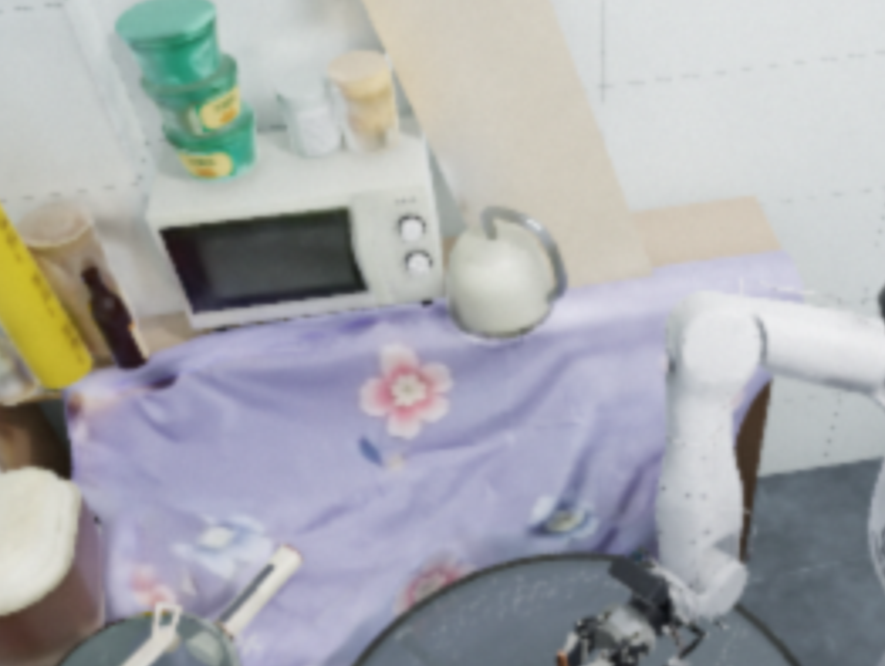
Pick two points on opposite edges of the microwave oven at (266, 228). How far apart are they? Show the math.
True span ≈ 46.3 cm
Edges: (155, 242), (435, 209)
Span in the image = √((435 - 155)² + (242 - 209)²) = 282 px
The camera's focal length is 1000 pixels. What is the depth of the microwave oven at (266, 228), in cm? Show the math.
Depth = focal length · true span / span in the image = 1000 · 46.3 / 282 = 164.2 cm
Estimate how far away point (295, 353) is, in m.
1.78
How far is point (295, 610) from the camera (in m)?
1.68
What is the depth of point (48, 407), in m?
2.02
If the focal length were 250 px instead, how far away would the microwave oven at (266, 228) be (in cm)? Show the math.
Depth = focal length · true span / span in the image = 250 · 46.3 / 282 = 41.0 cm
